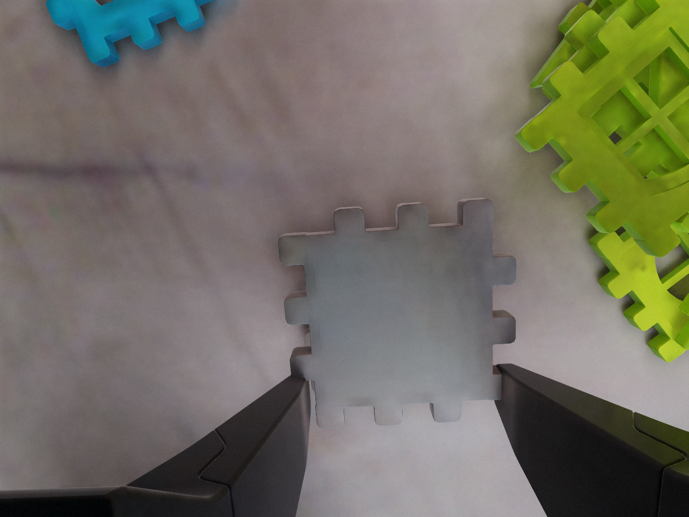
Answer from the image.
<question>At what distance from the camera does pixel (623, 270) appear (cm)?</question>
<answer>13.1 cm</answer>
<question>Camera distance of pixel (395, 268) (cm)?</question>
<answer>9.5 cm</answer>
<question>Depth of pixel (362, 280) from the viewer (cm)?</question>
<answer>9.6 cm</answer>
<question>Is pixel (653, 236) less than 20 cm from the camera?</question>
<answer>yep</answer>
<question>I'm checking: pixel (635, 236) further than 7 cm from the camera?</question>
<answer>yep</answer>
